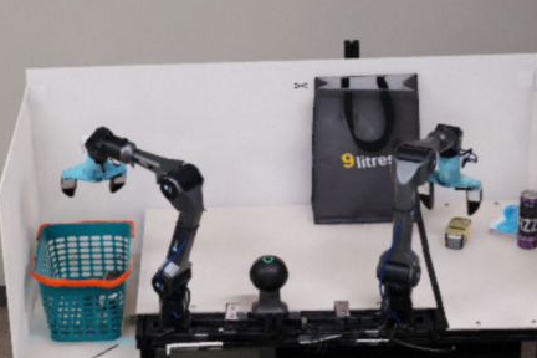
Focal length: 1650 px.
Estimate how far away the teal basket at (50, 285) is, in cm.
438.2
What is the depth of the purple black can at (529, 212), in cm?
455.8
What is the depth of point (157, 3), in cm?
538.1
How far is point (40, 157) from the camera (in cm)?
472.6
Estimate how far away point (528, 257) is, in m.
4.419
